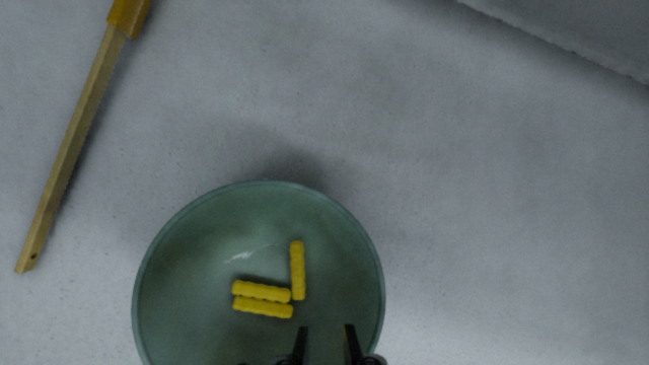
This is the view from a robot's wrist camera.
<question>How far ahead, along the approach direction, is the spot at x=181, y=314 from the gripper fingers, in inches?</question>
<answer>1.5 in</answer>
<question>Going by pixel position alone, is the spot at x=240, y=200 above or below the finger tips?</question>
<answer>above</answer>
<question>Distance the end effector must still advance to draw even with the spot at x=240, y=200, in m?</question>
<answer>0.042 m</answer>
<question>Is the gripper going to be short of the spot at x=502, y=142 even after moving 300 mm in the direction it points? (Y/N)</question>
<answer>N</answer>
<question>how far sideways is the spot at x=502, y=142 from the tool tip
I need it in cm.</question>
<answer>19.3 cm right</answer>
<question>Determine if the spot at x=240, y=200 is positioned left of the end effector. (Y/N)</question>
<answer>Y</answer>
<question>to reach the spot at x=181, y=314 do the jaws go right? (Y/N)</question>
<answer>N</answer>
